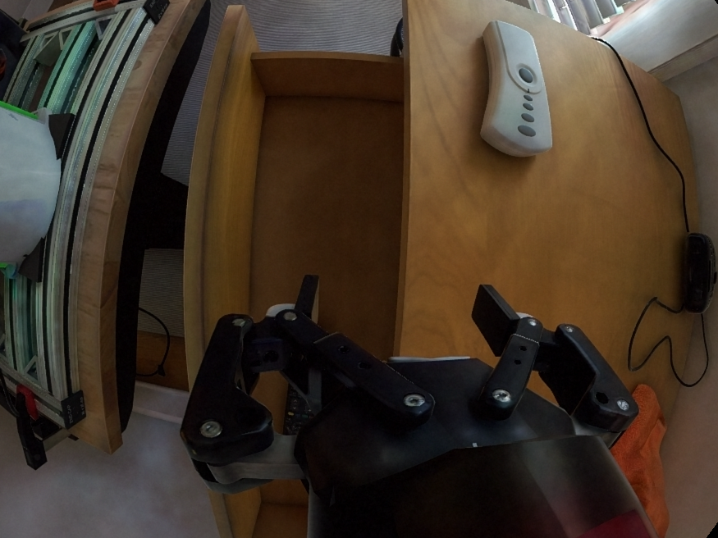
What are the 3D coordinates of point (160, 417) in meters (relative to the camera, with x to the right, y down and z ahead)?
(-0.648, 0.496, 0.794)

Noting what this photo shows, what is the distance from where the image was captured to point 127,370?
301 millimetres

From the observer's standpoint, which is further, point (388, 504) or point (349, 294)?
point (349, 294)

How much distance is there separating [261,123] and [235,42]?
0.544ft

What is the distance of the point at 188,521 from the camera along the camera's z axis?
430mm

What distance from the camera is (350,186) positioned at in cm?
43.6

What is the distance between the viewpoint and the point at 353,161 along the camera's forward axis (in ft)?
1.424

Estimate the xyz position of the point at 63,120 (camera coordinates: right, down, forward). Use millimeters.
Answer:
(-287, -144, 178)

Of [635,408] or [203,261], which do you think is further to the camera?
[203,261]

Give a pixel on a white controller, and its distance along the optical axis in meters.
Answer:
(519, 129), 0.197 meters

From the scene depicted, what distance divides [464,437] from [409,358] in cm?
3.6

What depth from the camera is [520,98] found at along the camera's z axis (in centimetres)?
19.3

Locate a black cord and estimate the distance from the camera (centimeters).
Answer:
(641,317), 22.3 centimeters

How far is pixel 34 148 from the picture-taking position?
0.153 m

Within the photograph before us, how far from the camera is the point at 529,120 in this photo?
0.642ft

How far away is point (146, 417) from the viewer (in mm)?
774

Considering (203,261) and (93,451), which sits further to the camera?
(93,451)

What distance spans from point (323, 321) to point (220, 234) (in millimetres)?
204

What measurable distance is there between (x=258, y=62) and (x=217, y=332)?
374mm
